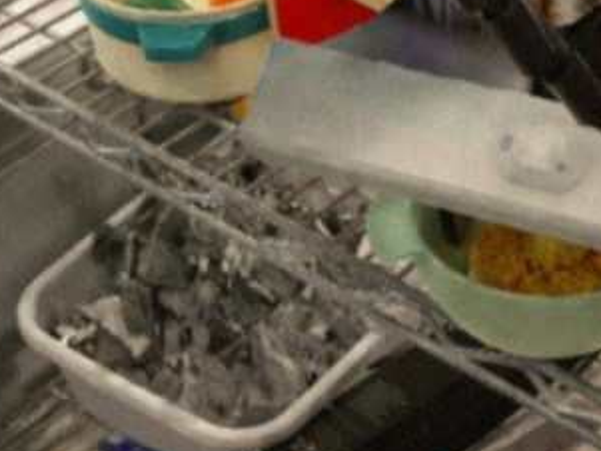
Q1. Guess how far the point at [356, 20] is from the lens. Answer in a sentence.
A1. From the look of it, the point at [356, 20] is 685 mm from the camera.

Q2. Given the point at [594, 224] and the point at [324, 254], return the one closer to the camera. Answer in a sentence.
A2. Looking at the point at [594, 224] and the point at [324, 254], the camera sits closer to the point at [594, 224].

Q3. How far is the point at [324, 190] to the point at [328, 218]? Answer in a sentence.
A3. The distance from the point at [324, 190] to the point at [328, 218] is 87 mm.

Q4. What distance separates the point at [584, 0] from the camera? Answer in a sentence.
A4. From where the picture was taken, the point at [584, 0] is about 472 mm away.

Q5. Does the gap between the lens and the point at [328, 218] exceed 960 mm? Yes or no?
A5. Yes.

